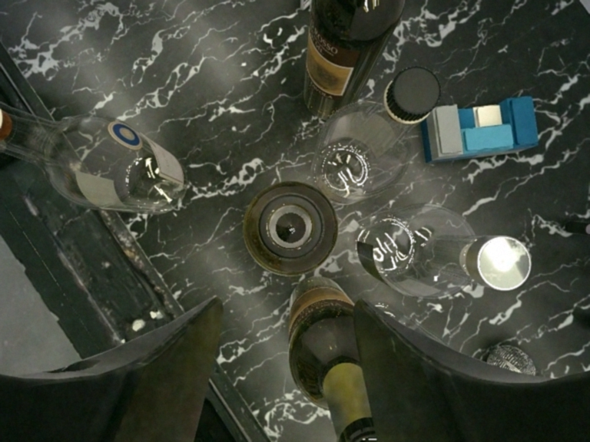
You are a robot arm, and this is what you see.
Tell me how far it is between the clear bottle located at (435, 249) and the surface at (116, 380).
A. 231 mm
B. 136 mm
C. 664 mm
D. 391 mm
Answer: A
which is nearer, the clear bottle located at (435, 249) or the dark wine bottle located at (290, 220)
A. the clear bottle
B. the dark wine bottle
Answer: A
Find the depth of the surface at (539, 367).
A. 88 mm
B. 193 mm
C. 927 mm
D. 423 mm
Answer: D
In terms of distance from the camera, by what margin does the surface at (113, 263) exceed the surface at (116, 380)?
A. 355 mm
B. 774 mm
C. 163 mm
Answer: A
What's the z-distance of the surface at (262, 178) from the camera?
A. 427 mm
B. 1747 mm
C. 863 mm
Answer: A
